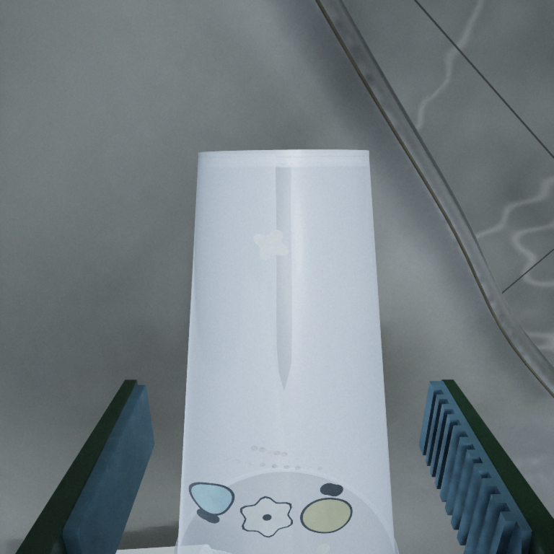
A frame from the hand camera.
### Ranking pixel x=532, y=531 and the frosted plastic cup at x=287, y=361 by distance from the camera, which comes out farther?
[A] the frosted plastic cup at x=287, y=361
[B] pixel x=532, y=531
A

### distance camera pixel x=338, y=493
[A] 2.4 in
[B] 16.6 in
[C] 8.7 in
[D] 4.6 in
D

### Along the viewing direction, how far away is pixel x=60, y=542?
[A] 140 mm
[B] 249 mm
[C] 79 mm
C

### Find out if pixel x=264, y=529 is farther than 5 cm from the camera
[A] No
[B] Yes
B

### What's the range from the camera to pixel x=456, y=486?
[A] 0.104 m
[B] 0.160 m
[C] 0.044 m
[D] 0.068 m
A

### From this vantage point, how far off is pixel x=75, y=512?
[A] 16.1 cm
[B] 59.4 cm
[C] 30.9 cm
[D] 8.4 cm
D

